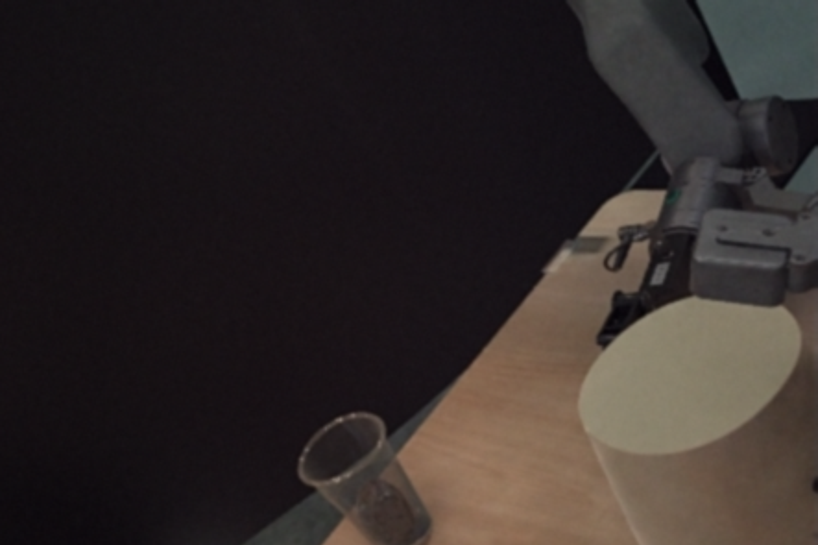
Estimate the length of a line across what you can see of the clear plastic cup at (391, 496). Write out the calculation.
True size ≈ 10.9 cm
Opposite edges: (321, 430), (429, 533)
Apparent size = √((429 − 321)² + (533 − 430)²) = 149 px
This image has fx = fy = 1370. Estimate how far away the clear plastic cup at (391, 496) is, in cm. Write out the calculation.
Depth = focal length × true size / apparent size = 1370 × 10.9 / 149 = 100.2 cm
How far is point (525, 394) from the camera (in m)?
1.075
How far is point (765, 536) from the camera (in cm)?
76.0
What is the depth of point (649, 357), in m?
0.814
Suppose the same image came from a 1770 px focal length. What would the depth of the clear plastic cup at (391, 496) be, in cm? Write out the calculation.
Depth = focal length × true size / apparent size = 1770 × 10.9 / 149 = 129.5 cm
